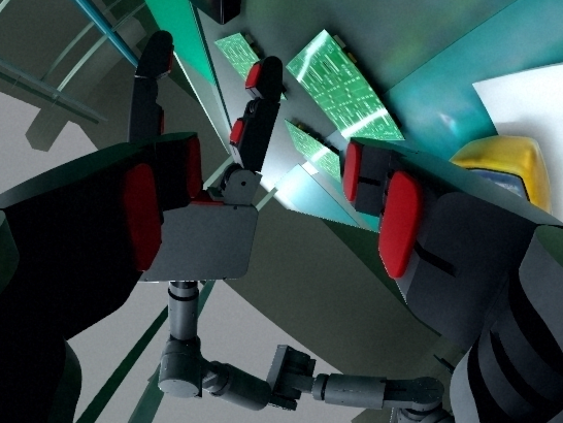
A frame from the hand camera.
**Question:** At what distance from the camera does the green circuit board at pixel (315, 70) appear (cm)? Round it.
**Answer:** 27 cm

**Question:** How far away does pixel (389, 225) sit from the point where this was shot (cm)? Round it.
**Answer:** 9 cm

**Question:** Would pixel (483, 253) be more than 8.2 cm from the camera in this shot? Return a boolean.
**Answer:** false

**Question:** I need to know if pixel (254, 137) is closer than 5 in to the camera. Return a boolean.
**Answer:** false

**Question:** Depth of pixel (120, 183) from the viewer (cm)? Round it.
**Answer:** 6 cm

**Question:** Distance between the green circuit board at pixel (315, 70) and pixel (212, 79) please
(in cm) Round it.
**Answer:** 53 cm

